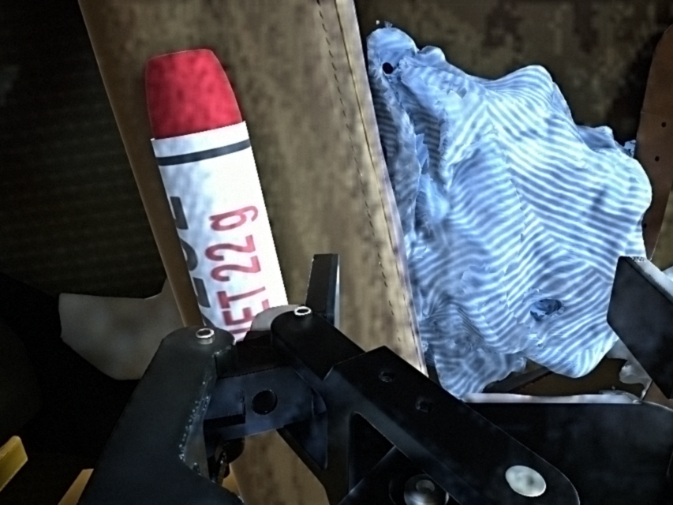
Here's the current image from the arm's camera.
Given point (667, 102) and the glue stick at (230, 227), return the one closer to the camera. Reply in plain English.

The glue stick at (230, 227) is nearer.

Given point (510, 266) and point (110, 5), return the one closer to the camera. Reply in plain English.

Point (110, 5) is nearer.

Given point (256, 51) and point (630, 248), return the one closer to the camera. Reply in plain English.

Point (256, 51) is nearer.

